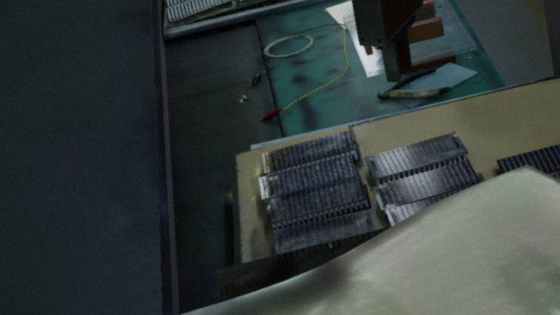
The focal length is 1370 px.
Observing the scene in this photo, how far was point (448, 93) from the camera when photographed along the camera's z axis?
2.161 meters

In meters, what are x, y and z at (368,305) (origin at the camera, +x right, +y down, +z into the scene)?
(0.093, 0.155, 1.430)

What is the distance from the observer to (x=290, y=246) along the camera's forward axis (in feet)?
5.765

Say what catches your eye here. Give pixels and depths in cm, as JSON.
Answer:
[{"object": "pliers", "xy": [435, 91], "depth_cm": 214.7}, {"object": "rectangular module", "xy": [425, 151], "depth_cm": 189.3}]

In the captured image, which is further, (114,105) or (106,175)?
(114,105)

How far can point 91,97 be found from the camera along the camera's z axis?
240.1 cm

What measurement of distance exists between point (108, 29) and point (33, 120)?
0.377 metres

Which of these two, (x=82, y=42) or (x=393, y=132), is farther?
(x=82, y=42)

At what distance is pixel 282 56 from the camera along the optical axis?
2425mm

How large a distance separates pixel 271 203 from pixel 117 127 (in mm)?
490

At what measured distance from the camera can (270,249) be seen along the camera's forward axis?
1.801 meters

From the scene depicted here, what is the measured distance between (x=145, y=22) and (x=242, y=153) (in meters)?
0.685

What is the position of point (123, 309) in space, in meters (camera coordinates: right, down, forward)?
(-0.202, 0.196, 1.768)

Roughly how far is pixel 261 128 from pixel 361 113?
0.171m

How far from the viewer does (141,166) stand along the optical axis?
6.949 ft

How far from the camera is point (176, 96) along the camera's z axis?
241.6cm

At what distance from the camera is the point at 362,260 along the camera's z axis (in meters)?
1.514

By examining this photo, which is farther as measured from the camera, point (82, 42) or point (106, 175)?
point (82, 42)
